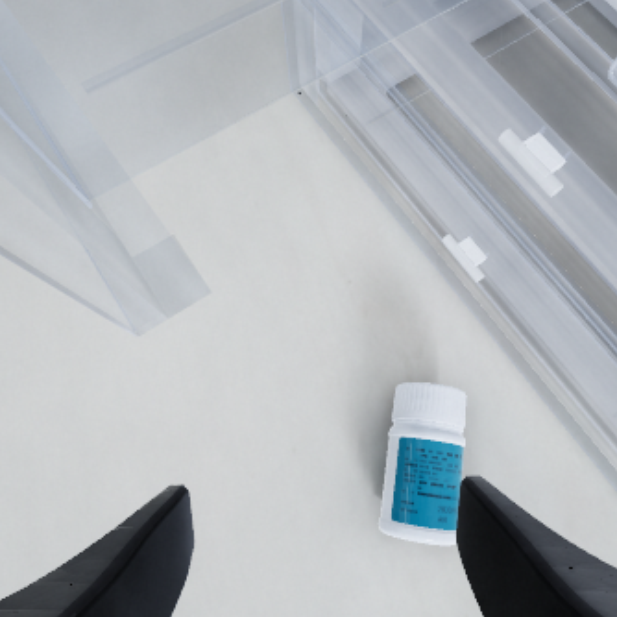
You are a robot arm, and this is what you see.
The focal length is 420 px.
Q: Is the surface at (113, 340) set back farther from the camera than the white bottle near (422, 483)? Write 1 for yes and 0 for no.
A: 1
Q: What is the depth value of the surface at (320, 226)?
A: Approximately 10.6 inches
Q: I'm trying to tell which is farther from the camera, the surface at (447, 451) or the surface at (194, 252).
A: The surface at (194, 252)
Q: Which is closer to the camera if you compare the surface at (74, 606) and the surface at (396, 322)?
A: The surface at (74, 606)
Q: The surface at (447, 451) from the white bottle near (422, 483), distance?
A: Approximately 0.7 inches
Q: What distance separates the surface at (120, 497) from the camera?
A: Approximately 8.7 inches
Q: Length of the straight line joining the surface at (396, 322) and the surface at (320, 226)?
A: Approximately 3.0 inches
